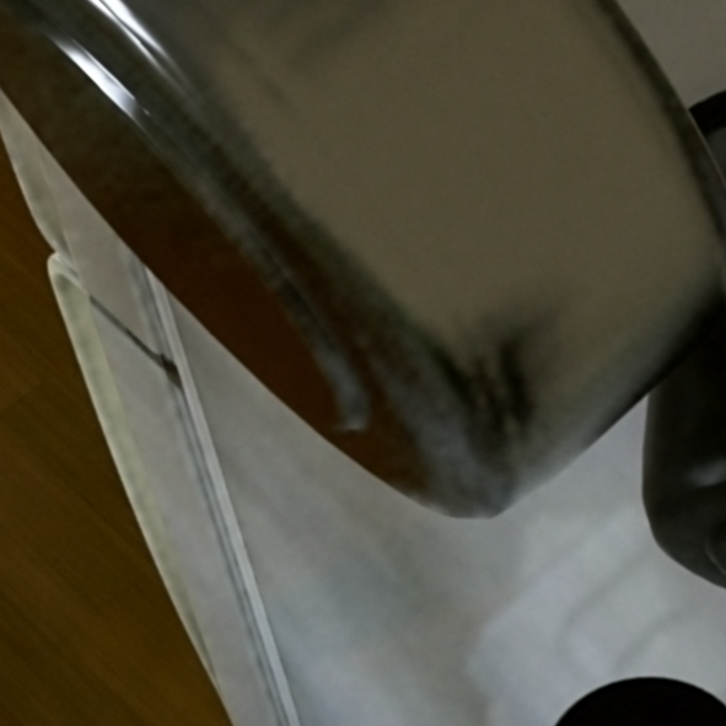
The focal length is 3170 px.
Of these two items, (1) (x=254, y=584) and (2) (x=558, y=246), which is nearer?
(2) (x=558, y=246)

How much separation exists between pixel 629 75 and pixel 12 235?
2.641m

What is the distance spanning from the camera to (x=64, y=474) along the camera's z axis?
3.092 m

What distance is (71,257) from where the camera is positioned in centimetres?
162.6

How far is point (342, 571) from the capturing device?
1572mm

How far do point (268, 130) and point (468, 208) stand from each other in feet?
0.158

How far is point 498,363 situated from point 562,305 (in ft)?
0.065

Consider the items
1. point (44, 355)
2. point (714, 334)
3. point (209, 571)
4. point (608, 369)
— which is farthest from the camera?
point (44, 355)

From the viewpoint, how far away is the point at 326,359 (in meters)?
0.747

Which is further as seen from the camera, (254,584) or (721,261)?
(254,584)

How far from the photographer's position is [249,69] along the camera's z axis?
0.681 metres

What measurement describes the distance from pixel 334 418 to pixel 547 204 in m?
0.111

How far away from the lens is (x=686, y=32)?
1.013m

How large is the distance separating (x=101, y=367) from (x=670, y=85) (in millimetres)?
1085

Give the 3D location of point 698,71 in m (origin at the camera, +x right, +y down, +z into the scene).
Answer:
(0.106, -0.092, 1.002)

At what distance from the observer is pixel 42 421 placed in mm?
3139

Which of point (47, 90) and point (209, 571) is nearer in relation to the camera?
point (47, 90)

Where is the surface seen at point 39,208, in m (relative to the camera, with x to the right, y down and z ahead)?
(-0.167, -0.080, 1.645)

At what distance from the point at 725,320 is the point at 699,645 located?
0.463 m

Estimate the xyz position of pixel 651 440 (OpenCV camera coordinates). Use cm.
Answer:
(8.0, 2.1, 87.6)

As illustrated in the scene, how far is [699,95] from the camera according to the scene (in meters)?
0.996

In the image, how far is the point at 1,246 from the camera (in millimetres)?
3301

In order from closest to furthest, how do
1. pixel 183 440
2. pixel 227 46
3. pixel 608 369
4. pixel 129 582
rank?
pixel 227 46, pixel 608 369, pixel 183 440, pixel 129 582
